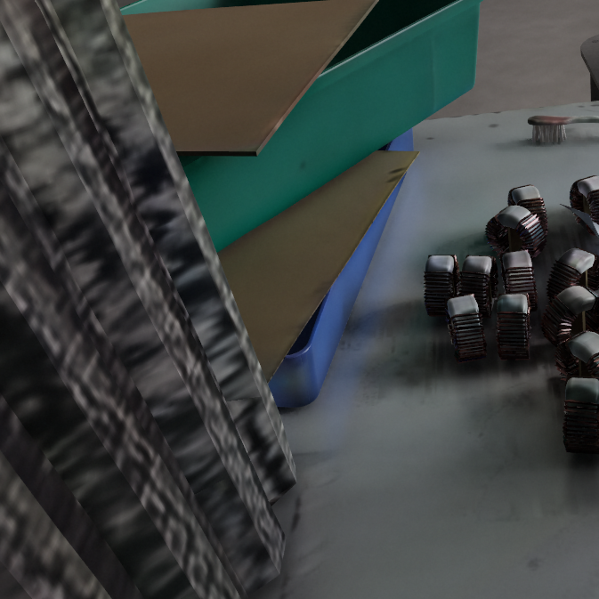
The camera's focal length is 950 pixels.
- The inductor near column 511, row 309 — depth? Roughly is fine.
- In this image, the depth of the inductor near column 511, row 309 is roughly 49cm.
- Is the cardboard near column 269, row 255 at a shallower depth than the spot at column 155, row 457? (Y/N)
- N
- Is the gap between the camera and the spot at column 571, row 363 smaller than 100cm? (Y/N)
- Y
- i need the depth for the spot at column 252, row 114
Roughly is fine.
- The photo places the spot at column 252, row 114 at a depth of 54cm.
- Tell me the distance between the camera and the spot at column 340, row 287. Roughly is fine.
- The spot at column 340, row 287 has a depth from the camera of 55cm.
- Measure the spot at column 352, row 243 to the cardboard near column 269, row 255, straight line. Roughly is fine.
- The distance separating the spot at column 352, row 243 and the cardboard near column 269, row 255 is roughly 5cm.
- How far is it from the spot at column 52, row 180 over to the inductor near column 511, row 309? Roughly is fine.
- The actual distance between the spot at column 52, row 180 and the inductor near column 511, row 309 is close to 26cm.
